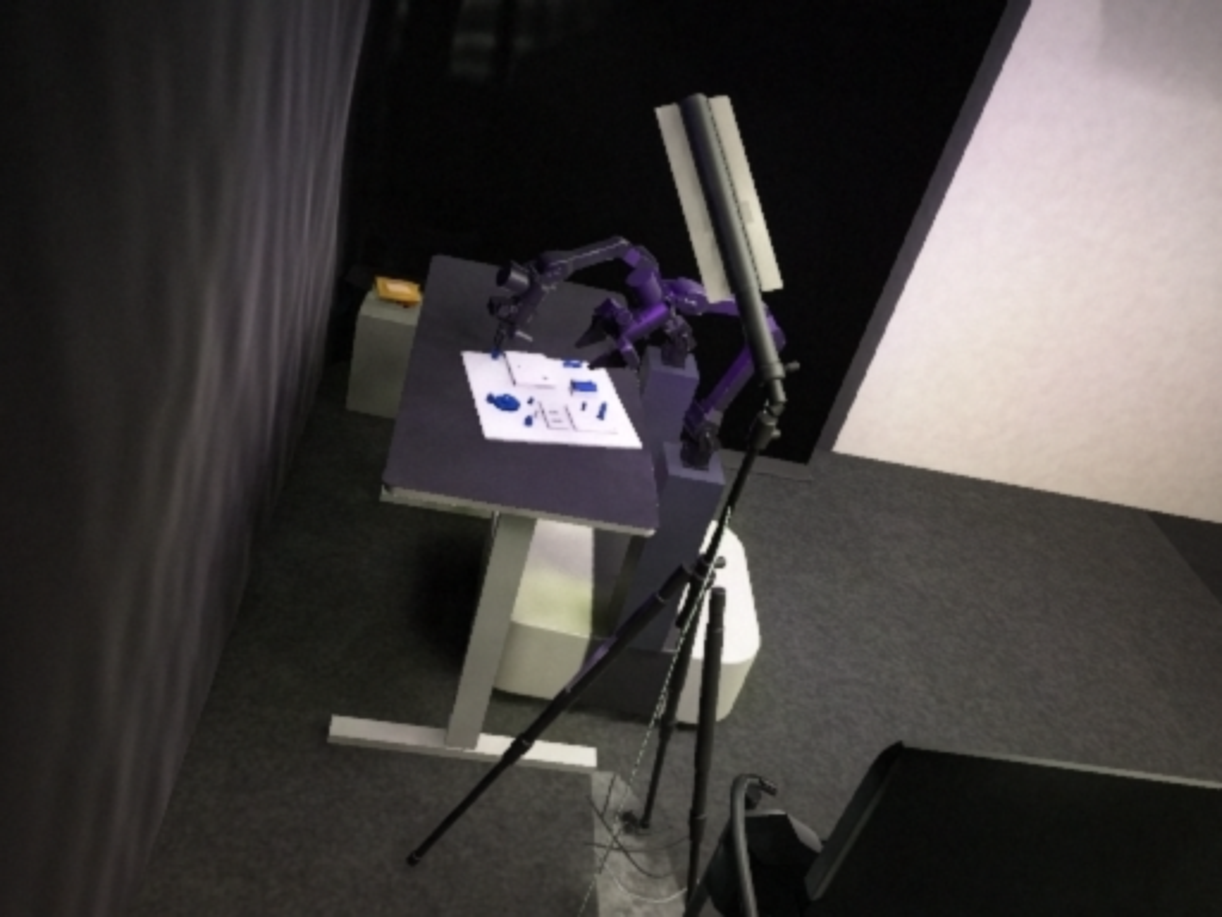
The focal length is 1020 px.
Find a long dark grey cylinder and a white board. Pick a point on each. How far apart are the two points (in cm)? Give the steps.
Long dark grey cylinder: at (733, 213), depth ≈ 176.4 cm
White board: at (550, 428), depth ≈ 240.6 cm
Gap across the image ≈ 49.9 cm
Depth gap = 240.6 - 176.4 = 64.2 cm
Straight-line distance = sqrt(gap across the image^2 + depth gap^2) = sqrt(49.9^2 + 64.2^2) = 81.3 cm
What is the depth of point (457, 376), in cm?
251.3
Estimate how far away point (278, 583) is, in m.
2.99
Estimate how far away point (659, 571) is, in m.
2.56
